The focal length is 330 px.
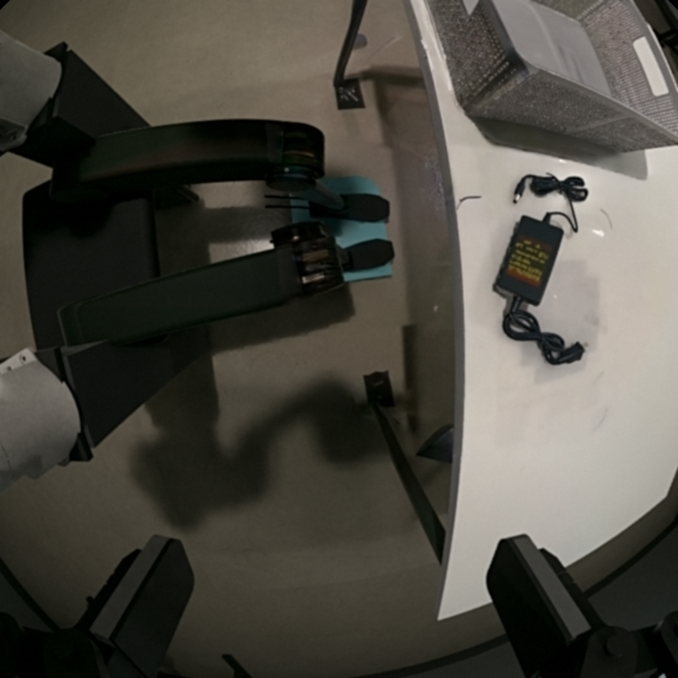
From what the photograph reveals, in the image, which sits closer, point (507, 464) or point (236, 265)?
point (507, 464)

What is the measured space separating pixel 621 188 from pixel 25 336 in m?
1.890

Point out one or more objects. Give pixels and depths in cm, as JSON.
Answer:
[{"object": "black power cord", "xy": [524, 284], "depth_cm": 29.1}, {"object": "gray container", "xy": [531, 81], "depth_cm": 18.7}]

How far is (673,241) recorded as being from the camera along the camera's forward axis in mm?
354

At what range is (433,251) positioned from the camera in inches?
42.21

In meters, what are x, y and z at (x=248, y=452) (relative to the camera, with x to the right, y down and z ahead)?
(-0.338, 0.424, 1.136)

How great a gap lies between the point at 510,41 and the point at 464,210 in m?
0.182

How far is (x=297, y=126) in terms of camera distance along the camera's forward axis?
463 millimetres

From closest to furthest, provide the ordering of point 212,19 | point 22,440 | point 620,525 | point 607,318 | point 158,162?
point 22,440 < point 607,318 < point 158,162 < point 620,525 < point 212,19

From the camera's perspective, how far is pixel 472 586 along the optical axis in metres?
0.431

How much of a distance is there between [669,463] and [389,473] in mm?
1007

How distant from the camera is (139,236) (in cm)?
54.6

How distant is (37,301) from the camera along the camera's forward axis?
1.746 feet

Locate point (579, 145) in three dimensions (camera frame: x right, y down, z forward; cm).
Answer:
(33.0, -26.6, 30.4)

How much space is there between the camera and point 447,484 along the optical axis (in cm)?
127.0

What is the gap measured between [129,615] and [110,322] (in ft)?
1.775

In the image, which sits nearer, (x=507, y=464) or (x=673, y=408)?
(x=507, y=464)

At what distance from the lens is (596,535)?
0.468 metres
